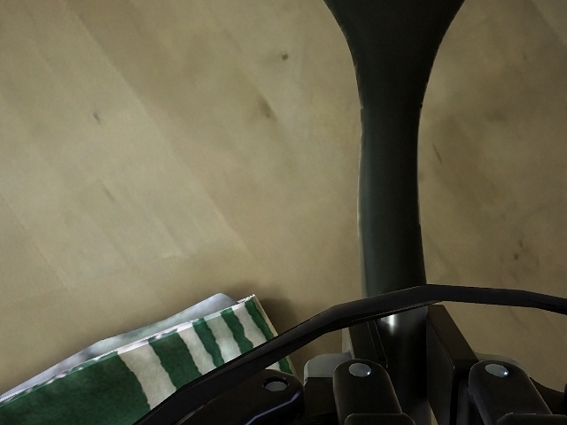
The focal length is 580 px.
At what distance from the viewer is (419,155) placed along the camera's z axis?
27.4 cm

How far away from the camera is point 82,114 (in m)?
0.261

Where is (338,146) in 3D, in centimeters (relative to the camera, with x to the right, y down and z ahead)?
(2.6, -3.1, 27.1)

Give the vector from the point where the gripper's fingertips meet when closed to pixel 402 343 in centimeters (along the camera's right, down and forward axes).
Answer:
(0.0, -0.1, -1.5)

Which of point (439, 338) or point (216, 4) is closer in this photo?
point (439, 338)

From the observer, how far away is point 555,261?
27.5cm

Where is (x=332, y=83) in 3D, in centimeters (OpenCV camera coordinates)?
(2.3, -6.1, 27.3)

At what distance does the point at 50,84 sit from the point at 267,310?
5.56 inches

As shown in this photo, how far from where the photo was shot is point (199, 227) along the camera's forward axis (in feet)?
0.855

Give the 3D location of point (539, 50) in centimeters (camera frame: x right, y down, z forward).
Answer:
(12.6, -8.0, 28.5)

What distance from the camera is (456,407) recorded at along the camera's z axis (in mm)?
132

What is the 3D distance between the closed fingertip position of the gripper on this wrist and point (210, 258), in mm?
113

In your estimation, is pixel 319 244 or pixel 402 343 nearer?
pixel 402 343

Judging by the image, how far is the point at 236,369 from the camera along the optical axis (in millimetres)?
81

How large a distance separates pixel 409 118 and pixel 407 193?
0.021 meters

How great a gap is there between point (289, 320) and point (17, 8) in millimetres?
188

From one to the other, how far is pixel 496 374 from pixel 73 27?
23.4 centimetres

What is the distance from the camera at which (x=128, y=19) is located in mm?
267

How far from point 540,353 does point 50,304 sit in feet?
0.735

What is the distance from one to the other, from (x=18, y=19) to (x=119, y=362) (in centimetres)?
16.2

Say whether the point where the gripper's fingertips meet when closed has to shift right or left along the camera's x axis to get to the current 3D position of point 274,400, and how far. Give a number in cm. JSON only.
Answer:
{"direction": "left", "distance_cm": 3.3}

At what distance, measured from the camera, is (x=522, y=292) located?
0.280 ft

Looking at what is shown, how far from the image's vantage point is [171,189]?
10.28 inches

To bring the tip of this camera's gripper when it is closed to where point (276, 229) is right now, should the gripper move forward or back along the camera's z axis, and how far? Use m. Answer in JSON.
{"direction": "forward", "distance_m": 0.095}
